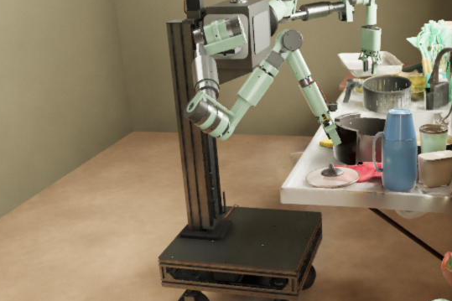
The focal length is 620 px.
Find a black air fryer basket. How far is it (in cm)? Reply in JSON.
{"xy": [374, 87], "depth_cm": 283.6}
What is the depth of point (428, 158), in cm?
185.8
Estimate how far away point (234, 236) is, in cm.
265.3
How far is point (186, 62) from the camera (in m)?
2.393
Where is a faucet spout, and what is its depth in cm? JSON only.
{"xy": [433, 75], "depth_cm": 249.4}
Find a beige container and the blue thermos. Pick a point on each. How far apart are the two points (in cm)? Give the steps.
Beige container: pixel (442, 164), depth ≈ 185.7 cm
Blue thermos: pixel (398, 168), depth ≈ 182.8 cm
Offset across the image ≈ 13.8 cm
Depth offset = 185.7 − 182.8 = 2.9 cm
Total distance = √(offset across the image² + depth offset²) = √(13.8² + 2.9²) = 14.1 cm
